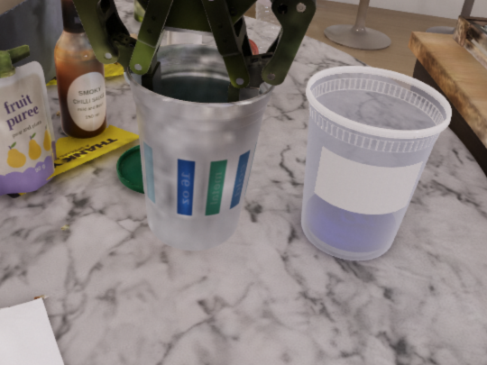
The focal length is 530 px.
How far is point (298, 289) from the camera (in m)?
0.427
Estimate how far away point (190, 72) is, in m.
0.386
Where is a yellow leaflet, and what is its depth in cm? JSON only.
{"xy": [109, 141], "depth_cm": 57.7}
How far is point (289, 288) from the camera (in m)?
0.427
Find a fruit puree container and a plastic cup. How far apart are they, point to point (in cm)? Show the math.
Fruit puree container: at (25, 106), depth ≈ 47.3 cm
Plastic cup: at (379, 132), depth ≈ 37.9 cm
Offset across the image ≈ 29.5 cm
Depth offset = 47.3 - 37.9 = 9.4 cm
Distance = √(offset across the image² + depth offset²) = √(29.5² + 9.4²) = 31.0 cm
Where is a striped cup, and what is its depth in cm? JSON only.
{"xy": [205, 179], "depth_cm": 33.4}
